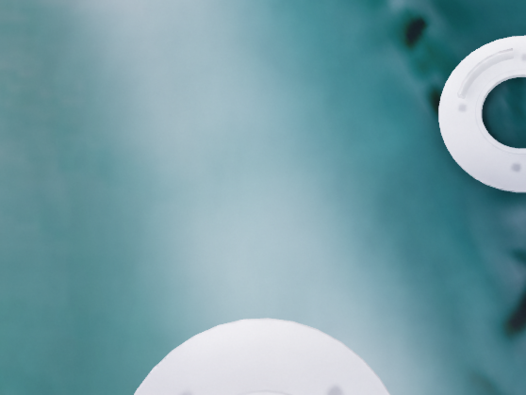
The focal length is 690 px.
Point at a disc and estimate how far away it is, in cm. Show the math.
Position in the image: (514, 57)
Edges: (525, 36), (525, 192)
Size in the image = 192 - 36 = 156 px
Physical size ≈ 4.6 cm
Depth = focal length · physical size / size in the image = 690 · 4.6 / 156 = 20.3 cm
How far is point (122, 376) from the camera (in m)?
0.225
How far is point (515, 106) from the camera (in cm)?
19.9
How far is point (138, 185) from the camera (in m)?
0.239
